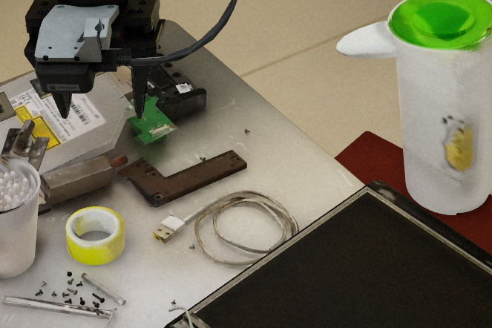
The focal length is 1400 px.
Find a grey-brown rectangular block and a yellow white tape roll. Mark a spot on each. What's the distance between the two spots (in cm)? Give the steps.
Grey-brown rectangular block: pixel (62, 189), depth ≈ 120.7 cm
Yellow white tape roll: pixel (113, 250), depth ≈ 116.5 cm
Difference in the image plane ≈ 6.9 cm
Depth difference = 120.7 - 116.5 = 4.2 cm
Total distance = √(difference in the image plane² + depth difference²) = √(6.9² + 4.2²) = 8.1 cm
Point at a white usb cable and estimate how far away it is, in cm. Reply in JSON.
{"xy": [175, 225], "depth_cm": 119.8}
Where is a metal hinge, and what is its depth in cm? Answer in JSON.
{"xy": [14, 142], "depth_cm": 123.8}
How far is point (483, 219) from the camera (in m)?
1.595
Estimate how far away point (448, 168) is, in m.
1.555
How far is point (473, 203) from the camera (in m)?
1.593
